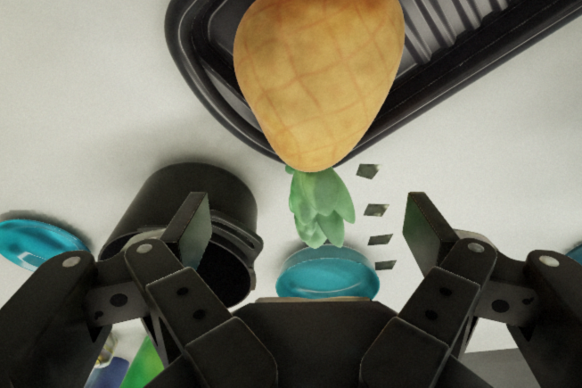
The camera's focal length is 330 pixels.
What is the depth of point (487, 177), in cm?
29.9
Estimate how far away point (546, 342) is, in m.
0.085
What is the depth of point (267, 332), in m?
0.075
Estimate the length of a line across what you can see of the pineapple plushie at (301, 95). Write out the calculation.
Real size ≈ 7.3 cm
Opposite edges: (236, 77), (375, 116)
Size in pixels = √((375 - 236)² + (116 - 77)²) = 144 px
